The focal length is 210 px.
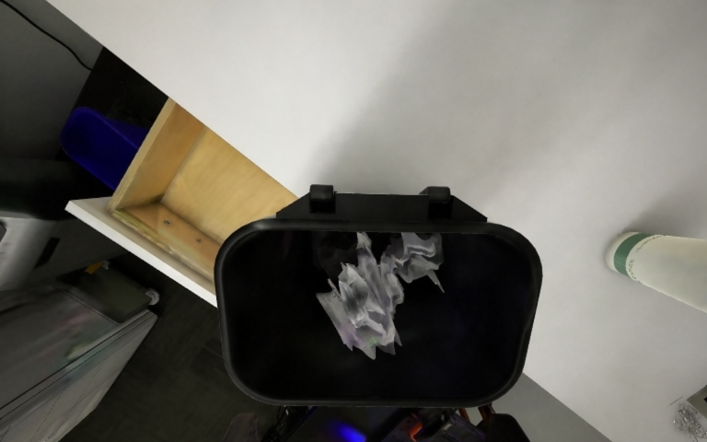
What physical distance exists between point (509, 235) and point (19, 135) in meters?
1.66

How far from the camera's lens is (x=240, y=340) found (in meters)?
0.14

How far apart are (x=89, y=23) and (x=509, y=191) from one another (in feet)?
1.77

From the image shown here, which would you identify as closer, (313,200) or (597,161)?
(313,200)

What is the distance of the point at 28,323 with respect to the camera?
0.86 metres

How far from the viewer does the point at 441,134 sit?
0.26m

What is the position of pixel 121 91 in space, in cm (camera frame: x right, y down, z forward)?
(-113.9, -63.6, 102.0)

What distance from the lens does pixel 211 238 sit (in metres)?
0.45

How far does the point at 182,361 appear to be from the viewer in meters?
1.33

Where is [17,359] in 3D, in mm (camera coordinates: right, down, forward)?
(-1260, 520, 778)

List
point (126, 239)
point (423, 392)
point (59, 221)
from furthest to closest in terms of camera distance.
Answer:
point (59, 221), point (126, 239), point (423, 392)

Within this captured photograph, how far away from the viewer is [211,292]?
362mm

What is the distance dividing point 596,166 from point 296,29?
0.41 meters

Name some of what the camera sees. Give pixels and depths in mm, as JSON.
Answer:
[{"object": "white paper cup", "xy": [671, 277], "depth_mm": 225}, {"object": "crumpled paper", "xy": [353, 319], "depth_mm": 152}]

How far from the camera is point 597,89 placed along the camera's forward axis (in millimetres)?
249

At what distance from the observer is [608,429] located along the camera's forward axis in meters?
0.35

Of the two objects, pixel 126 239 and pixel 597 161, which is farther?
pixel 126 239

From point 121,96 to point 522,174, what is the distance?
165.8 centimetres
